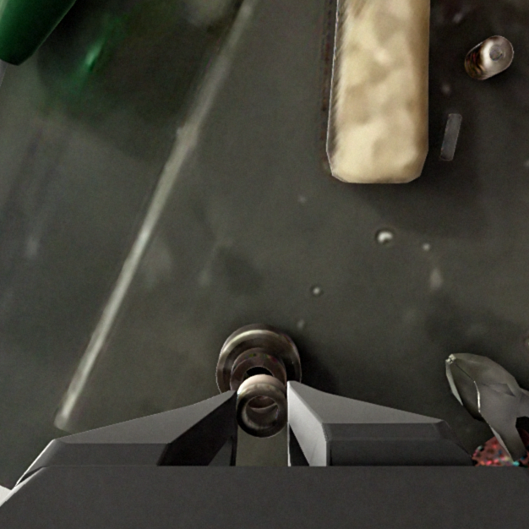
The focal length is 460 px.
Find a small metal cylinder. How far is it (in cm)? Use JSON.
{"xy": [499, 52], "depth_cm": 14.9}
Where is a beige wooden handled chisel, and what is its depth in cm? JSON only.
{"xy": [391, 78], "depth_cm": 13.1}
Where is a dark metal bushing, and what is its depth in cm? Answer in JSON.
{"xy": [255, 359], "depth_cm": 15.1}
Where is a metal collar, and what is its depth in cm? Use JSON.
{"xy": [277, 390], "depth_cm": 13.1}
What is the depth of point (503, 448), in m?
0.167
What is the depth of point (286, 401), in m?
0.131
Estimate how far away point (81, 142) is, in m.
0.164
